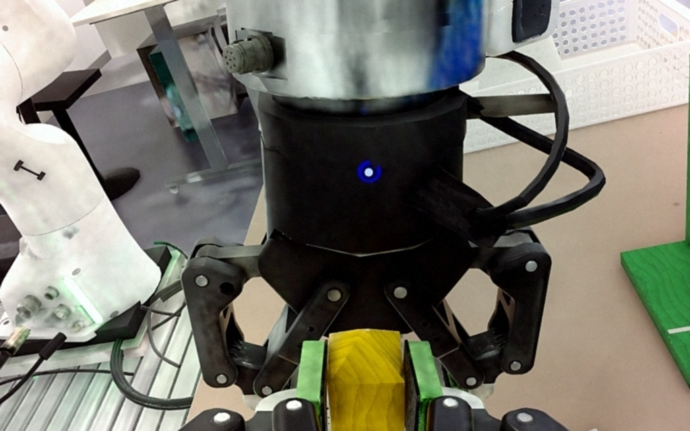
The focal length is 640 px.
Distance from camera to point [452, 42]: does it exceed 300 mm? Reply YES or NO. NO.
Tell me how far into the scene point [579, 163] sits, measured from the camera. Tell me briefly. Close to 245 mm.
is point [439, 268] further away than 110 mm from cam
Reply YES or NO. YES.
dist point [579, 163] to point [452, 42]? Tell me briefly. Somewhere around 88 mm.
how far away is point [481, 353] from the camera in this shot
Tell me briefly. That's 271 mm.
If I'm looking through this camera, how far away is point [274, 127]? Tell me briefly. Depth: 211 mm.
